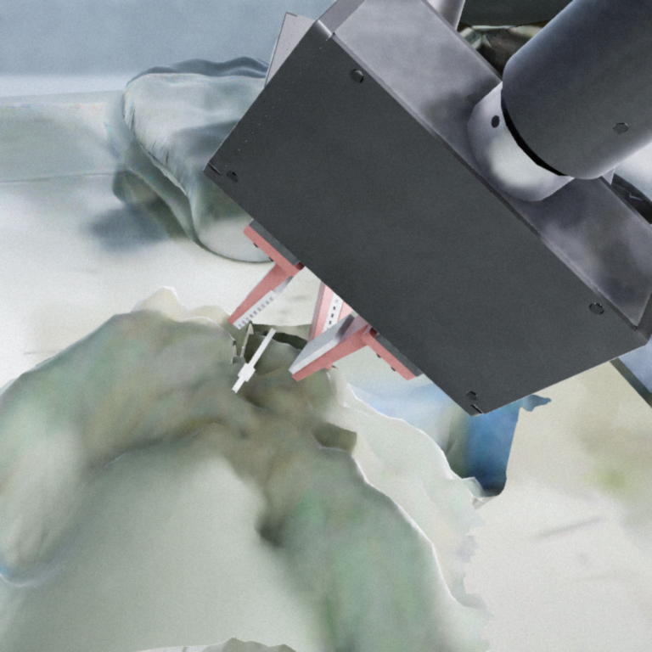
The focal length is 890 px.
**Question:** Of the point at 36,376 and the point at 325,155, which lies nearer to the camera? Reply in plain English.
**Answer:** The point at 325,155 is nearer the lens.

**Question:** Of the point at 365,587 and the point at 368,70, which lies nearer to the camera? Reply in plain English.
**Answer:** The point at 368,70 is nearer the lens.

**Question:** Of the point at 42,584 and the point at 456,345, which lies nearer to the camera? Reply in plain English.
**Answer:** The point at 456,345 is nearer the lens.

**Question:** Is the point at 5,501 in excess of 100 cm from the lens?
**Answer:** no

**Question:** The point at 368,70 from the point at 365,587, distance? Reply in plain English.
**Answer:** I get 24.4 cm.

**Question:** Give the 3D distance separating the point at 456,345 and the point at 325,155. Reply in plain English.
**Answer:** Around 8.4 cm.

